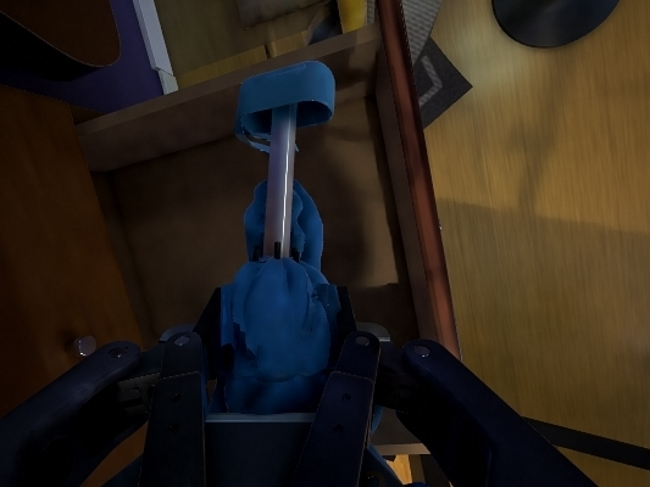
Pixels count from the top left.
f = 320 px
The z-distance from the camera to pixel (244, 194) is 0.40 meters.
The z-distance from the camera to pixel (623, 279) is 1.13 meters.
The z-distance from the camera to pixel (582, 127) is 1.07 meters.
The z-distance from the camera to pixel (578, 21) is 0.99 meters.
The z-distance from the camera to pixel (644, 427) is 1.21 meters.
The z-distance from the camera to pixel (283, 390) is 0.11 meters.
